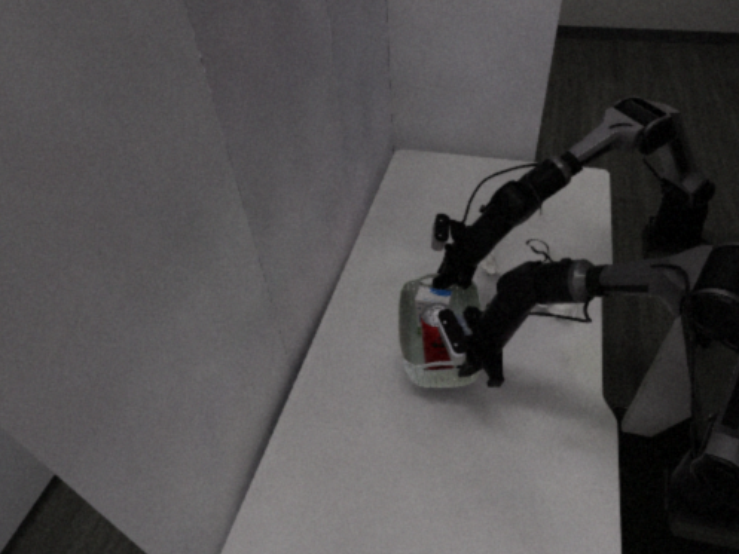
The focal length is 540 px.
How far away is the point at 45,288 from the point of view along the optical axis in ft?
1.56

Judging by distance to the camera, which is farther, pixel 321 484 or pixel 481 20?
pixel 481 20

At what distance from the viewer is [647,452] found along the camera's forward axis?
1501 mm

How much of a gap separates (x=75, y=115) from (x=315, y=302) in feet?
2.26

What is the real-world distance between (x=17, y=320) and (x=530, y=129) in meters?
1.29

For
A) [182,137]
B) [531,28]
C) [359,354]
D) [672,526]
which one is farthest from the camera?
[531,28]

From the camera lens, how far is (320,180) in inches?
41.19

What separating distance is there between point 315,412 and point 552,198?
819 millimetres

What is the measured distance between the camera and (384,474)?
905mm

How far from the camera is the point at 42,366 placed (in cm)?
48.1

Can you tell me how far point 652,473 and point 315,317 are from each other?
41.59 inches

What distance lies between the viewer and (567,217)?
1.32m

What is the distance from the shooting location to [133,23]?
531 mm

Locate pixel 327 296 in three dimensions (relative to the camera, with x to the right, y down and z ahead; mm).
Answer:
(-89, 43, 1192)

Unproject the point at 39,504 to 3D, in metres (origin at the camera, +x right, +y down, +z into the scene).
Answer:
(-1.015, 0.703, 1.711)

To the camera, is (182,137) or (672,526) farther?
(672,526)

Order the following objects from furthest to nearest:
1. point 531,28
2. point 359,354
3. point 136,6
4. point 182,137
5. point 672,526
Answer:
point 531,28 > point 359,354 > point 672,526 > point 182,137 > point 136,6

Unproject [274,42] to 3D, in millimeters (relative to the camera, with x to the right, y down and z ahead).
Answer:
(-134, -335, 795)

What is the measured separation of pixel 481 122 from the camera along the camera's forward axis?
146.4 centimetres

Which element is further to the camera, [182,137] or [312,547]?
[312,547]

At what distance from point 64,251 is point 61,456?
0.19m

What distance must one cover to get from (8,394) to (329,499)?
558 mm

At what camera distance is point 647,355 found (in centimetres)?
190.0
